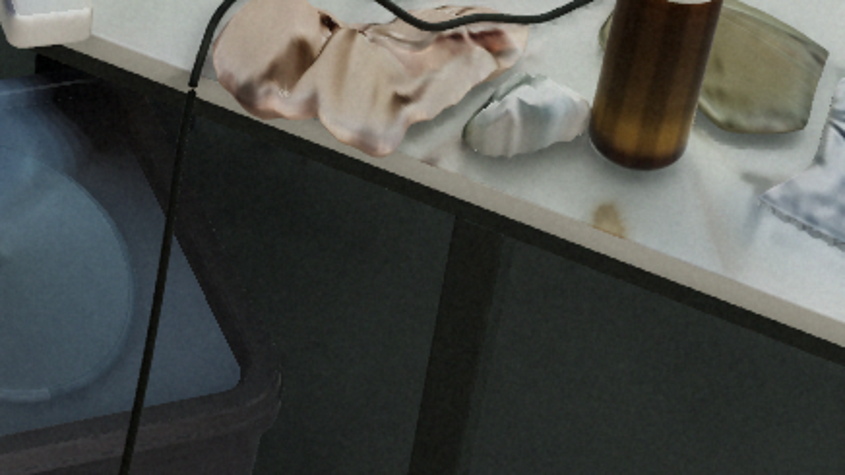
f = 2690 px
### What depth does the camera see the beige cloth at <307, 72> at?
About 1.96 m from the camera.

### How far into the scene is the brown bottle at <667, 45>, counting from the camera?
It's about 1.86 m away.

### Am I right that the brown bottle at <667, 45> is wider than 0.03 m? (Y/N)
Y

